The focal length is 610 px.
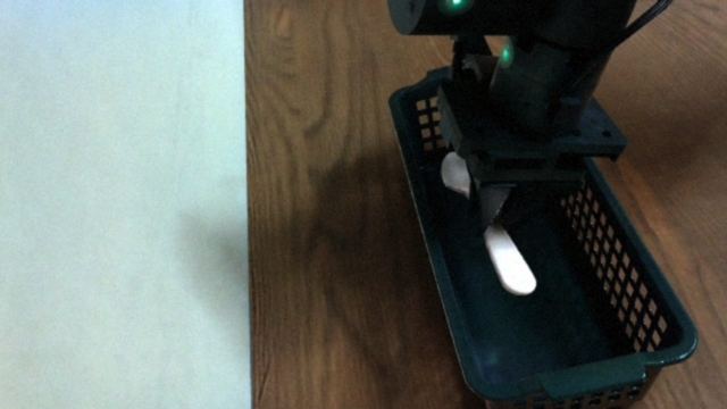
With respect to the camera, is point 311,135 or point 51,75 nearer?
point 51,75

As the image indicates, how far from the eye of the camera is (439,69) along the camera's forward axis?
0.53m

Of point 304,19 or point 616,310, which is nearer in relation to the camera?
point 616,310

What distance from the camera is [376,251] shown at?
0.53 m

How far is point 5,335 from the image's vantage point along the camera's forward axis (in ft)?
0.66

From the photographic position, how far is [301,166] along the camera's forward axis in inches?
24.44

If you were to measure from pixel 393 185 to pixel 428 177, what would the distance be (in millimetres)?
34

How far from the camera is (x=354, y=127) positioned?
25.43 inches

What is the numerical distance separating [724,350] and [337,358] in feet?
0.88

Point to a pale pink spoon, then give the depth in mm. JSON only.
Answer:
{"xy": [506, 261], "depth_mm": 395}

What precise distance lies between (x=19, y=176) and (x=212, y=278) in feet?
0.70

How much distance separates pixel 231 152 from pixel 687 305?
1.339 ft

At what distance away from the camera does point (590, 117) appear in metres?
0.37

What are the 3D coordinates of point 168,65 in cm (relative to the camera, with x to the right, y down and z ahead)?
(-14.6, -10.4, 45.6)

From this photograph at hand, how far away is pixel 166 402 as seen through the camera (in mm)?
311

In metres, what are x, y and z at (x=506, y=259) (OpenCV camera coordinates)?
(0.093, 0.036, 0.396)

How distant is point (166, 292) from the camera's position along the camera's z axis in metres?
0.35

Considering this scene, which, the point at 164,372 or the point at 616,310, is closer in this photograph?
the point at 164,372
